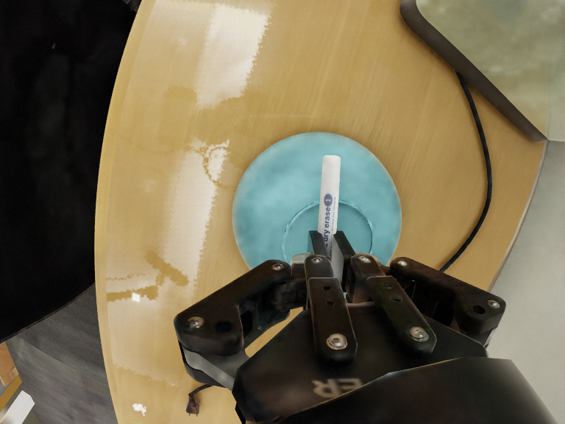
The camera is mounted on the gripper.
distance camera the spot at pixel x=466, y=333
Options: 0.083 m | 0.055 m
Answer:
0.083 m
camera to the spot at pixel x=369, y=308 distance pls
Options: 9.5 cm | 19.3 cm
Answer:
9.5 cm
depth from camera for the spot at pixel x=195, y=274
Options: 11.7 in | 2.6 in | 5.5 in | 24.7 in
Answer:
11.7 in
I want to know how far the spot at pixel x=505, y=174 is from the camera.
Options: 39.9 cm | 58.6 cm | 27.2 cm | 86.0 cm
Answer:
27.2 cm
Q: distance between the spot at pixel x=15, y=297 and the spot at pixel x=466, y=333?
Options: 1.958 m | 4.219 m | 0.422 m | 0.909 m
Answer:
0.422 m
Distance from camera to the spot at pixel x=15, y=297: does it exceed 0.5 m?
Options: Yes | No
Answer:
No
